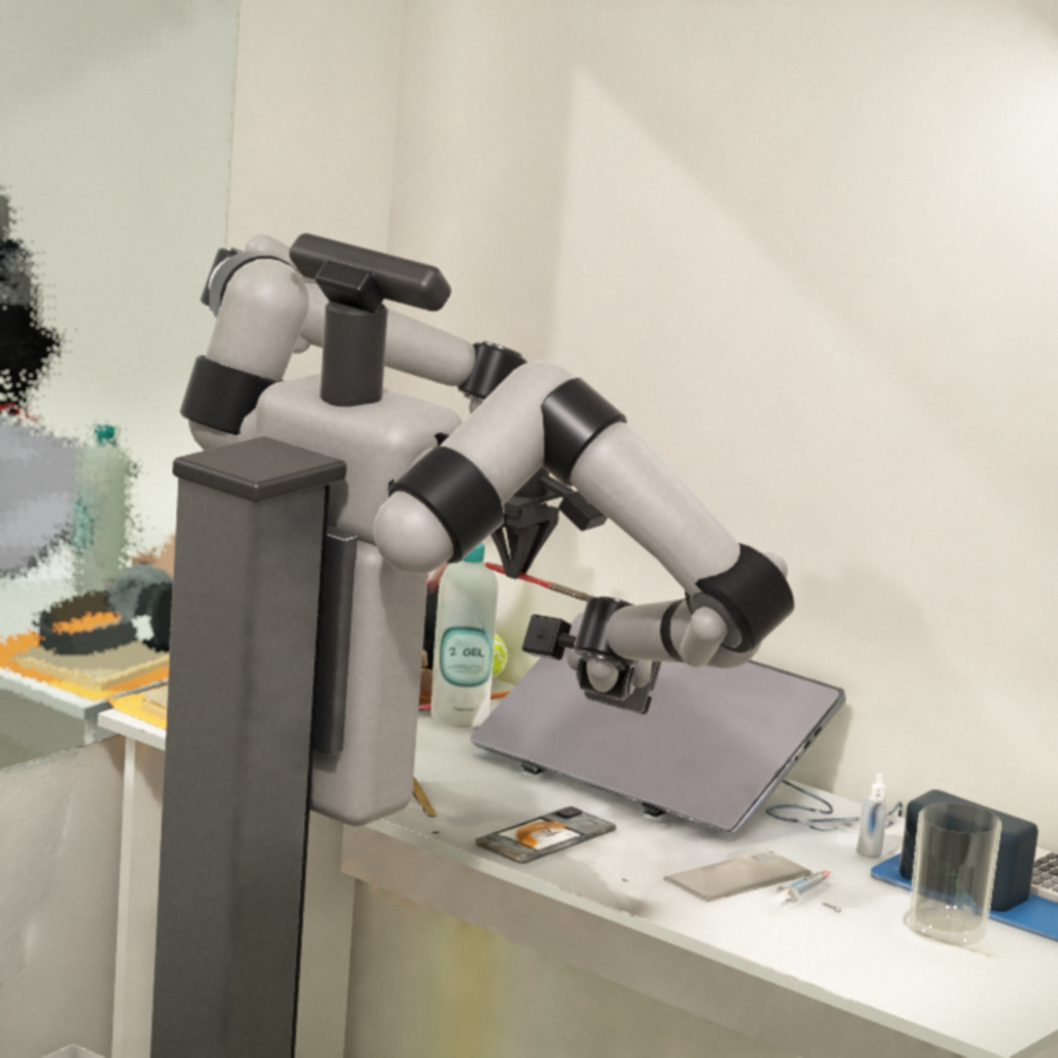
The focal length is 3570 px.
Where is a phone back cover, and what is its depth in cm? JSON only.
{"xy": [750, 869], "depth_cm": 375.6}
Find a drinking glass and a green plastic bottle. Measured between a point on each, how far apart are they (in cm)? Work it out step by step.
Drinking glass: at (959, 897), depth ≈ 359.5 cm
Green plastic bottle: at (466, 707), depth ≈ 409.2 cm
Difference in the image plane ≈ 53.2 cm
Depth difference = 409.2 − 359.5 = 49.7 cm
Distance = √(difference in the image plane² + depth difference²) = √(53.2² + 49.7²) = 72.8 cm
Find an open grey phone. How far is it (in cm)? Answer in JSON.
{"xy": [518, 842], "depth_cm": 376.7}
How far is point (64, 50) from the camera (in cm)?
377.4
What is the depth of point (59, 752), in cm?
404.4
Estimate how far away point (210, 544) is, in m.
3.311
